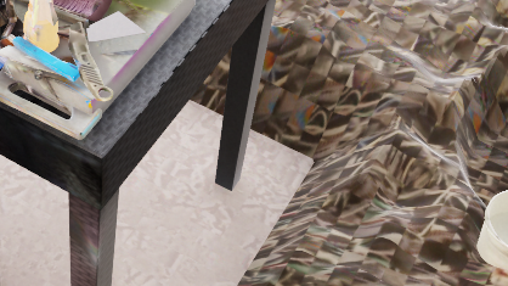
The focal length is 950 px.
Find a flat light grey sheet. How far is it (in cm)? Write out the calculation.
Position in the image: (119, 28)
Edges: (86, 30), (133, 22)
Size in pixels = √((133 − 86)² + (30 − 22)²) = 48 px
True size ≈ 7.0 cm
Distance from the camera = focal length × true size / size in pixels = 950 × 7.0 / 48 = 138.5 cm
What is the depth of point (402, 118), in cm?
207.8
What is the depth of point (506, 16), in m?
2.298
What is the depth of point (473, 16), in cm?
223.9
